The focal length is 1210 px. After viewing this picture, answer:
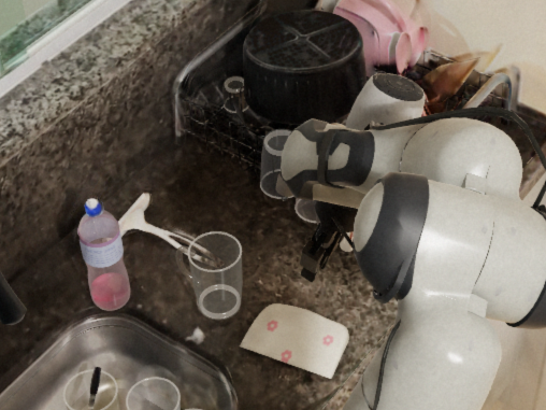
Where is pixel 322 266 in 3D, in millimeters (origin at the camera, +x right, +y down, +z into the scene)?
(74, 90, 1773)

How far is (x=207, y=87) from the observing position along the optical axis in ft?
7.223

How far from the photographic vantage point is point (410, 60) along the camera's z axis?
7.022 feet

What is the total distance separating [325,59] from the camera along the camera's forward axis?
1.976m

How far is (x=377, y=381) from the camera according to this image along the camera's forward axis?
109.1cm

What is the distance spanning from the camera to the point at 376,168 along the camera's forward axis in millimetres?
1286

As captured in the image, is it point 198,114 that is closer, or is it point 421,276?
point 421,276

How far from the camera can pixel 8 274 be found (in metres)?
1.937

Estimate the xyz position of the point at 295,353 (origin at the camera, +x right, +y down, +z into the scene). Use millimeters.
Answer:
(33, 224, 1820)

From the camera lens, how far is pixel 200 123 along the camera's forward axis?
6.932 ft

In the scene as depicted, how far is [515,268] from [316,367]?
2.493 ft

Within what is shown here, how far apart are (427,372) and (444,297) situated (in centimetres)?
7.1

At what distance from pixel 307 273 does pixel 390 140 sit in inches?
19.66

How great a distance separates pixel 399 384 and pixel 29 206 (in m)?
0.987

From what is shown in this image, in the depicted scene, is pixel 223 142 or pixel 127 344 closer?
pixel 127 344

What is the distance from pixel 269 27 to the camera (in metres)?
2.068

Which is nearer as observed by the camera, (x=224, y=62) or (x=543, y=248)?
(x=543, y=248)
